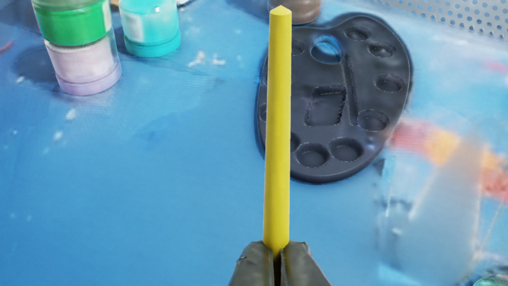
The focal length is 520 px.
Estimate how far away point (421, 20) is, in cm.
60.8
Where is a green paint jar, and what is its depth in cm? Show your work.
Position in the image: (68, 28)
Edge pixels: (39, 26), (112, 21)
Size in pixels = √((112 - 39)² + (26 - 21)²) = 73 px
Actual size ≈ 6.3 cm
Distance = focal length · actual size / size in pixels = 520 · 6.3 / 73 = 44.9 cm
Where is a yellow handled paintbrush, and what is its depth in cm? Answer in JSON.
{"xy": [281, 71], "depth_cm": 7.9}
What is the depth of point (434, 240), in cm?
38.3
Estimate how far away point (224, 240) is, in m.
0.384
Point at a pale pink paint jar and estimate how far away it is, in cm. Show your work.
Position in the image: (89, 67)
Edge pixels: (54, 69), (118, 56)
Size in pixels = √((118 - 54)² + (69 - 56)²) = 65 px
Actual size ≈ 6.0 cm
Distance = focal length · actual size / size in pixels = 520 · 6.0 / 65 = 48.0 cm
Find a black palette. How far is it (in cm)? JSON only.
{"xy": [343, 103], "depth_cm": 48.6}
